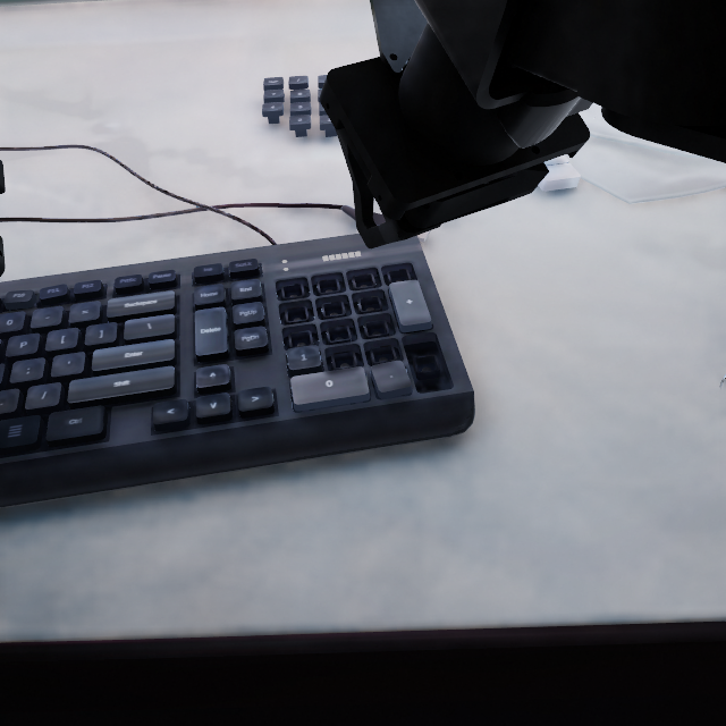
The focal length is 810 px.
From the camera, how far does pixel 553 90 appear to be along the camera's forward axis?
0.282m

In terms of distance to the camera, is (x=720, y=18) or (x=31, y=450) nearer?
(x=720, y=18)

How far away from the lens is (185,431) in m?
0.361

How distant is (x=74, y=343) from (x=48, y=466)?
0.242 ft

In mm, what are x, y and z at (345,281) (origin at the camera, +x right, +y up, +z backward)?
(-9, 43, -430)

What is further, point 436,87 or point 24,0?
point 24,0

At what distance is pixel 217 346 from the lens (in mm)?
393

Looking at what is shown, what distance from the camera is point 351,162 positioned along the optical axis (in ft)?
1.215

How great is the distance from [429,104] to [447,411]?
0.436 feet

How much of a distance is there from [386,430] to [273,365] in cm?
6.7

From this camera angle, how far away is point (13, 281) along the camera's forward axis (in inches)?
17.48

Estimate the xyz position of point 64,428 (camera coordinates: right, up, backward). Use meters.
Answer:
(-0.133, -0.029, -0.360)

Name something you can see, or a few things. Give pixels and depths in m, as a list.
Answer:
- quote keycap [70, 372]: 0.385 m
- menu keycap [13, 440]: 0.356 m
- delete keycap [212, 336]: 0.399 m

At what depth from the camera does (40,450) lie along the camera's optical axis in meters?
0.356

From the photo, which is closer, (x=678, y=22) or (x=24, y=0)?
(x=678, y=22)

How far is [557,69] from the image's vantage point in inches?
9.56

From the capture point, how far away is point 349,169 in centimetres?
38.0

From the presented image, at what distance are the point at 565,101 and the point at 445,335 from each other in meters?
0.140
